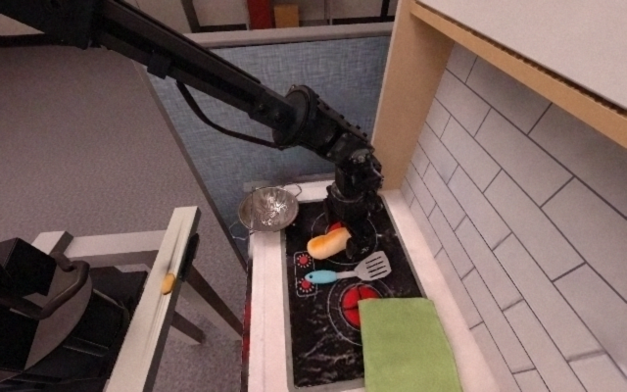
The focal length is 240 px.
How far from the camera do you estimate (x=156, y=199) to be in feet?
4.337

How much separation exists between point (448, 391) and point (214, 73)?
37.1 centimetres

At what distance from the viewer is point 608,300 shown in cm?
16.3

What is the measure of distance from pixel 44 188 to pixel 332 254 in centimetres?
187.9

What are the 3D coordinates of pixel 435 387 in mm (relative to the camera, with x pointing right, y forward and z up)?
(133, 266, -210)

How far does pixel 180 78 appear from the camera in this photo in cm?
13.8

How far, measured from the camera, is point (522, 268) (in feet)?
0.739

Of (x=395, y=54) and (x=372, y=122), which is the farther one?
(x=372, y=122)

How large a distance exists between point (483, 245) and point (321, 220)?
0.231 m

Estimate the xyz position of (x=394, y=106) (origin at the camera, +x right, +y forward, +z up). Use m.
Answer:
(0.112, 0.337, 0.124)

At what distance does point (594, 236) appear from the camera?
16.8cm

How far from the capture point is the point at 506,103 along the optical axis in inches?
8.82

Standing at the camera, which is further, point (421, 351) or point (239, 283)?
point (239, 283)

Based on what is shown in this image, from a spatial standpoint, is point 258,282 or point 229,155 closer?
point 258,282

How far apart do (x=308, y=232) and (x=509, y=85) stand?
0.308 m

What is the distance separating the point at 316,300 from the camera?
33.3 centimetres

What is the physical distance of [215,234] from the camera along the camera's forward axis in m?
1.166
